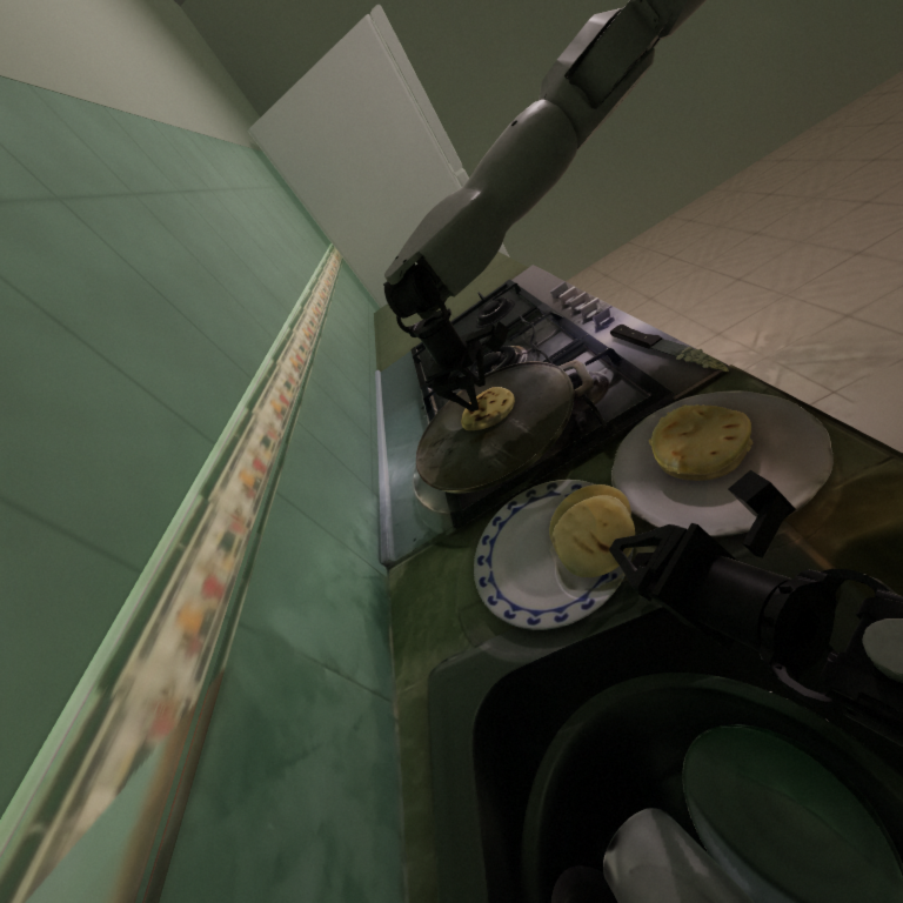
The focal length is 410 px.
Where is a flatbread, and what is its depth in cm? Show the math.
Pixel: (496, 405)
Opposite edges: (467, 430), (507, 389)
Apparent size = sqrt((507 - 467)^2 + (430 - 389)^2) = 57 px
Actual size ≈ 10.4 cm
Depth = focal length * actual size / apparent size = 410 * 10.4 / 57 = 74.8 cm
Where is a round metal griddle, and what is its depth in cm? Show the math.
Pixel: (543, 410)
Opposite edges: (423, 479), (585, 366)
Apparent size = sqrt((585 - 423)^2 + (479 - 366)^2) = 198 px
Actual size ≈ 34.0 cm
Depth = focal length * actual size / apparent size = 410 * 34.0 / 198 = 70.4 cm
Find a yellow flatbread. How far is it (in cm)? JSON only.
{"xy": [702, 449], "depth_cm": 47.9}
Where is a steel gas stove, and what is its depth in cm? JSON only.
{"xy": [403, 419], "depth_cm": 104.9}
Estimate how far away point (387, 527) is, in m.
0.756
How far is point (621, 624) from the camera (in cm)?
43.6
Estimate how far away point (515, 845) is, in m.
0.407
